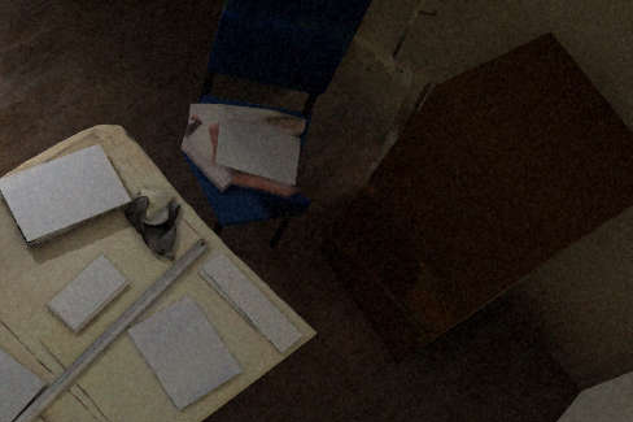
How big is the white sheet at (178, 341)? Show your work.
Real size ≈ 25.1 cm
Endpoints: (159, 312), (210, 390)
Size in pixels = sqrt((210 - 159)^2 + (390 - 312)^2) = 93 px
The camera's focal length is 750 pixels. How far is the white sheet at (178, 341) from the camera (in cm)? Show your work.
Depth = focal length * real size / size in pixels = 750 * 25.1 / 93 = 202.4 cm
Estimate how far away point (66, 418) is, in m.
1.866
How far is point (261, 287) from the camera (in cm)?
212.5
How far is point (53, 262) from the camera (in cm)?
200.7
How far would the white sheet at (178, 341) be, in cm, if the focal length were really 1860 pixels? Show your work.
Depth = focal length * real size / size in pixels = 1860 * 25.1 / 93 = 502.0 cm
